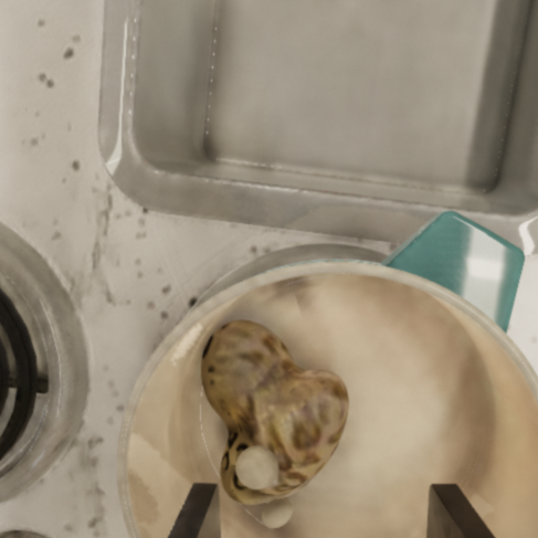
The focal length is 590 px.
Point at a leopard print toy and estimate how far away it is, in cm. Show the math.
Location: (272, 449)
Endpoints: (202, 384), (324, 465)
Size in the image = sqrt((324 - 202)^2 + (465 - 384)^2) = 146 px
True size ≈ 4.9 cm
Distance from the camera = focal length * true size / size in the image = 590 * 4.9 / 146 = 19.8 cm
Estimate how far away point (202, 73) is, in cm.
27.2
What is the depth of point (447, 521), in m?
0.128
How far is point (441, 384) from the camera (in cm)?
21.2
